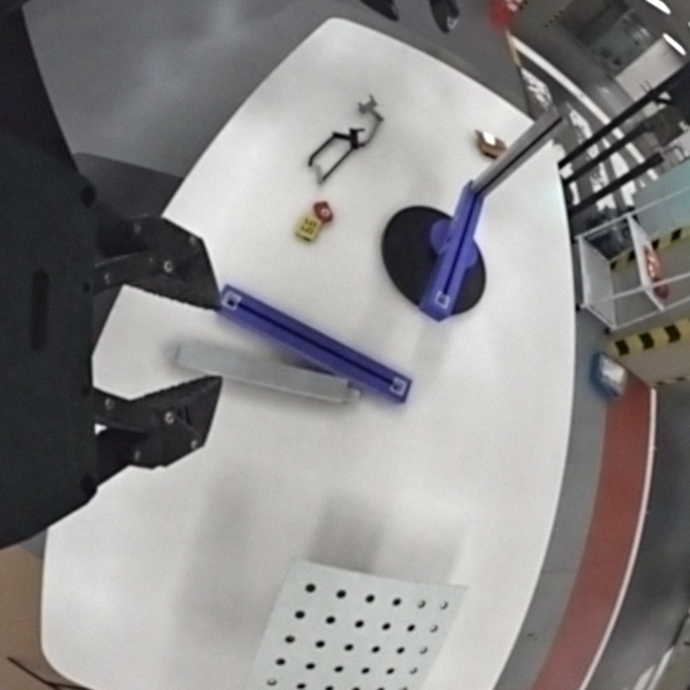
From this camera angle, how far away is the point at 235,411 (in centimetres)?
29.6

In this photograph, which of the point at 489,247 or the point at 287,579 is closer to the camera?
the point at 287,579

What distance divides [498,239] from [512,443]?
29.1 cm

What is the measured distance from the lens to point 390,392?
330 millimetres

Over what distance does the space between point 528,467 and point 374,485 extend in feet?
0.726

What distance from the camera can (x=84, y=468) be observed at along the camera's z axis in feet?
0.199

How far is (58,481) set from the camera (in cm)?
5.1

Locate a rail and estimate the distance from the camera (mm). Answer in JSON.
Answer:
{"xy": [253, 311], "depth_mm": 311}

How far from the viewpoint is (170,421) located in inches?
4.84

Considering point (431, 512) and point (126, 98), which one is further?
point (126, 98)

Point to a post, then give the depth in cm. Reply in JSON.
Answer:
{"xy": [235, 367], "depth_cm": 28.6}

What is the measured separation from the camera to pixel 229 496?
0.906 ft

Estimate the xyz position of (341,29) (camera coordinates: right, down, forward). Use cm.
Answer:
(-0.5, -66.5, 50.8)

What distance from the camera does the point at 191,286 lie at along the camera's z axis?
0.471ft

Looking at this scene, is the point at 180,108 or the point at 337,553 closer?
the point at 337,553

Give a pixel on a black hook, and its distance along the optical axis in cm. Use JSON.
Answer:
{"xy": [352, 135], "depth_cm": 39.1}

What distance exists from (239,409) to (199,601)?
0.196 m

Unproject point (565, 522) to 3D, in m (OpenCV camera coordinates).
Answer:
(1.168, 0.931, 1.381)

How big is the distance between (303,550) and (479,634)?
28.5 cm

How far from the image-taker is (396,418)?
0.344 meters
